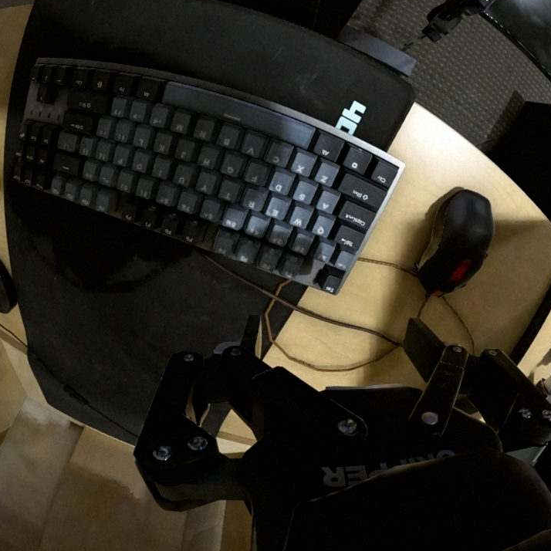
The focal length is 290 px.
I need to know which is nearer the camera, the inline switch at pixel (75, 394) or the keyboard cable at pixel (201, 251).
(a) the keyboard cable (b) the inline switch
(a)
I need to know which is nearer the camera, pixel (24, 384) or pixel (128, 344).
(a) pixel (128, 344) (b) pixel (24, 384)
(a)
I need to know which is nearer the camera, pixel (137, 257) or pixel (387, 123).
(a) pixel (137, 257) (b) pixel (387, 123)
(b)
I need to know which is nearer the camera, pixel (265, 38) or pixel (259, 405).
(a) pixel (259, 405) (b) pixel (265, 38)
(a)
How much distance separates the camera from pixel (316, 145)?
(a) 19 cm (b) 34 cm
(a)
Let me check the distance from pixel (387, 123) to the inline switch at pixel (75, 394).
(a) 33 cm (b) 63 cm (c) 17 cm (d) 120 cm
(b)
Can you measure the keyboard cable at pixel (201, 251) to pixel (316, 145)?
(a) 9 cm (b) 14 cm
(b)
